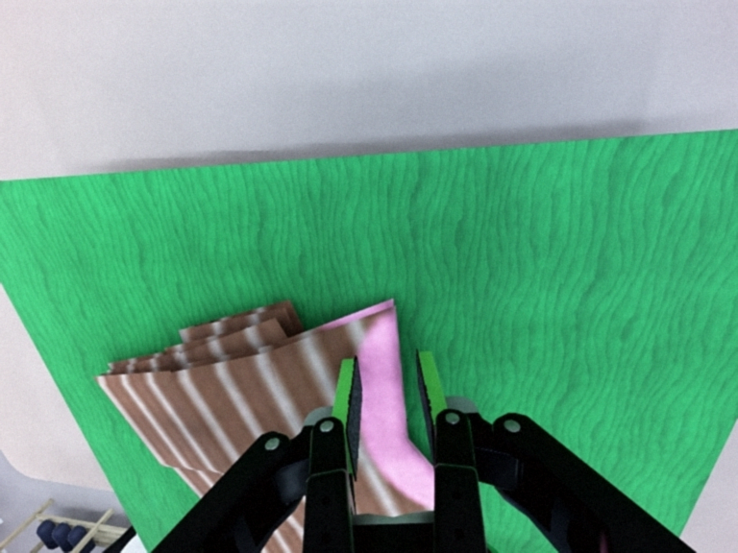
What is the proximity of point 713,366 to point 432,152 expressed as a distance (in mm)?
166

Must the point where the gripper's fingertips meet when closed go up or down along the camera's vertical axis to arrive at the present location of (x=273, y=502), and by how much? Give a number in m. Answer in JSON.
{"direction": "down", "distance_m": 0.031}

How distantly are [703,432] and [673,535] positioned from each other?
140mm

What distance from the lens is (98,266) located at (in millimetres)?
189

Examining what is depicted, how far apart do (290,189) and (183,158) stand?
17.2 centimetres

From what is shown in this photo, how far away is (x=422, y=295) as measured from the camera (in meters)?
0.158

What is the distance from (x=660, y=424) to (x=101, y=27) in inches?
17.69

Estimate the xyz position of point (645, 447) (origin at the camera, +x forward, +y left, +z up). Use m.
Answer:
(0.168, -0.151, -0.094)

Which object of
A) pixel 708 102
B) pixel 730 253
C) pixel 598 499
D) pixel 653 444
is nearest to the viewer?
pixel 598 499

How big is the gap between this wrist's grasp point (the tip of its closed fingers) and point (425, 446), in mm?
76

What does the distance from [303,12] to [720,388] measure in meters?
0.320

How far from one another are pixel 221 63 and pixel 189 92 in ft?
0.116

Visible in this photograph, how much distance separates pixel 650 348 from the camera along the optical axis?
147mm

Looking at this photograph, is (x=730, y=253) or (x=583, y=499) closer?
(x=583, y=499)

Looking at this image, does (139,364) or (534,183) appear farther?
(139,364)

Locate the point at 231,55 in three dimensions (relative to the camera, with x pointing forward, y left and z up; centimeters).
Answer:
(22.4, 10.0, 16.1)

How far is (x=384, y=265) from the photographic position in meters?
0.156

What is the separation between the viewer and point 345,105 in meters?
0.223

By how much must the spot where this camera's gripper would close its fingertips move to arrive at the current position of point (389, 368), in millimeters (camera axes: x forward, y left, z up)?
(9, -1, 1)

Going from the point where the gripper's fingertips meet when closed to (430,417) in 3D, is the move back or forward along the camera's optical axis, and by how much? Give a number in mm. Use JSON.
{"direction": "back", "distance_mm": 46}

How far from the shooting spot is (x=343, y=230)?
153mm

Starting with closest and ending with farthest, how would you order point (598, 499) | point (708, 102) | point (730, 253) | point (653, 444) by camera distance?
point (598, 499) → point (730, 253) → point (653, 444) → point (708, 102)

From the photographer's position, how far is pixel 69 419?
433 millimetres

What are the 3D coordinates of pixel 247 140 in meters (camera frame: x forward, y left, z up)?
(0.245, 0.097, 0.108)

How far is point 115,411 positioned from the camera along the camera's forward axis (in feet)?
0.790

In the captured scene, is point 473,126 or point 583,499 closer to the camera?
point 583,499

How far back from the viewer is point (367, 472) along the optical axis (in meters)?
0.189
